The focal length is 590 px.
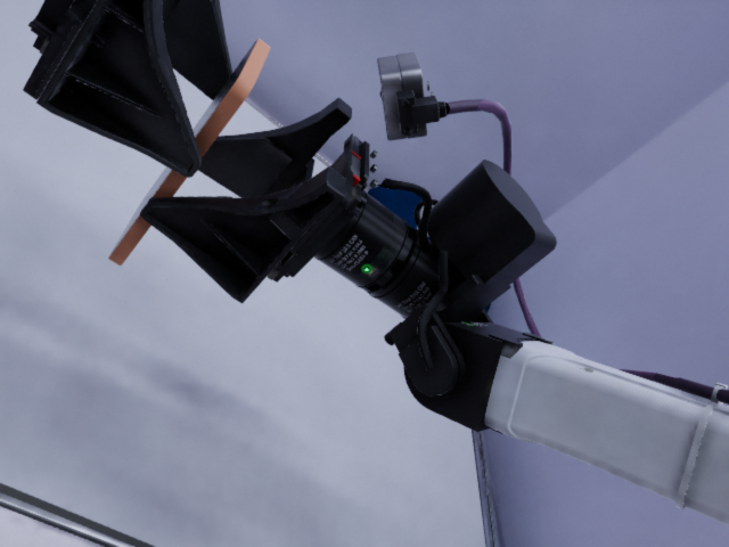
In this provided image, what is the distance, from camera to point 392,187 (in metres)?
0.356

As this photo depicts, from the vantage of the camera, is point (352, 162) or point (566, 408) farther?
point (352, 162)

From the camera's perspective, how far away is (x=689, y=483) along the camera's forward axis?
0.295m

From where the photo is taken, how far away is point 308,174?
16.53 inches

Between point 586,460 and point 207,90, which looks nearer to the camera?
point 586,460

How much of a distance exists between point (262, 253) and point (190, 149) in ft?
0.257

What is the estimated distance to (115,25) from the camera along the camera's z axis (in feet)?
0.899

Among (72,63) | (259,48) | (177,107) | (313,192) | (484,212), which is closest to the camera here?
(72,63)

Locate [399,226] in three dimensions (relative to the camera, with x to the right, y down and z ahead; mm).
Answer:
(23, -32, 398)

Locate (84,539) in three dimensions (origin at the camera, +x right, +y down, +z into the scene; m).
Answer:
(-0.194, 0.184, 0.408)

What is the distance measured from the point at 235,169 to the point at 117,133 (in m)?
0.125

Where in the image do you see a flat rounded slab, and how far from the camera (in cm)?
(219, 120), 31.8 cm

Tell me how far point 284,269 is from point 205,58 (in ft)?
0.474

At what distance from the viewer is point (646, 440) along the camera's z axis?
30.8 cm

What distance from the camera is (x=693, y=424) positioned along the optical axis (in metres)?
0.296

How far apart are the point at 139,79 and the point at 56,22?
0.048 m

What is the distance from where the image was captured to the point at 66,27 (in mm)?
256

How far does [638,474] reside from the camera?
31.0cm
